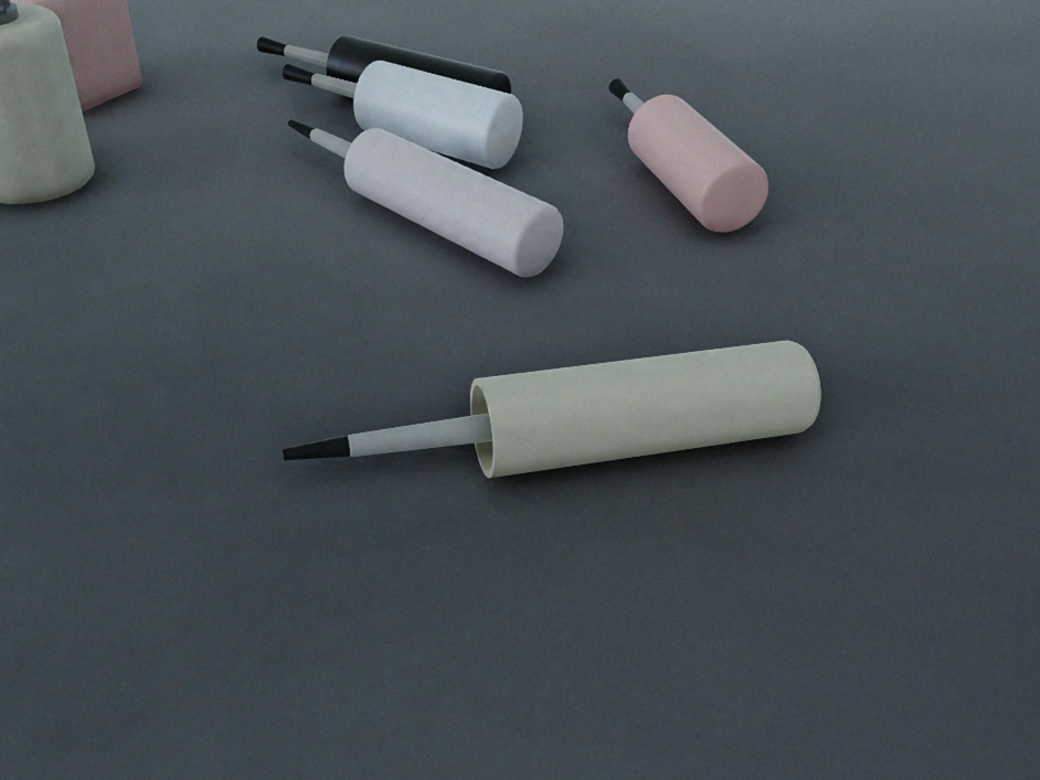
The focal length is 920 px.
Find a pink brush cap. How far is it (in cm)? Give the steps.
Pixel: (693, 155)
Edges: (655, 176), (709, 122)
Apparent size = √((709 − 655)² + (176 − 122)²) = 76 px
True size ≈ 1.7 cm
Distance = focal length × true size ÷ apparent size = 920 × 1.7 ÷ 76 = 20.6 cm
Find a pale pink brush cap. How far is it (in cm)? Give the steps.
Pixel: (533, 236)
Edges: (406, 218), (438, 154)
Apparent size = √((438 − 406)² + (218 − 154)²) = 72 px
True size ≈ 1.6 cm
Distance = focal length × true size ÷ apparent size = 920 × 1.6 ÷ 72 = 20.4 cm
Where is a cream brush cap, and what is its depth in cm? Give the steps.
Pixel: (591, 427)
Edges: (282, 456), (818, 380)
Apparent size = √((818 − 282)² + (456 − 380)²) = 541 px
True size ≈ 8.5 cm
Distance = focal length × true size ÷ apparent size = 920 × 8.5 ÷ 541 = 14.5 cm
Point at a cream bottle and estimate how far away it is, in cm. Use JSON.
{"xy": [7, 86], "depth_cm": 19.8}
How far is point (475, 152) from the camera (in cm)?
22.9
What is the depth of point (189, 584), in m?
0.130
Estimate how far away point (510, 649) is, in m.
0.123
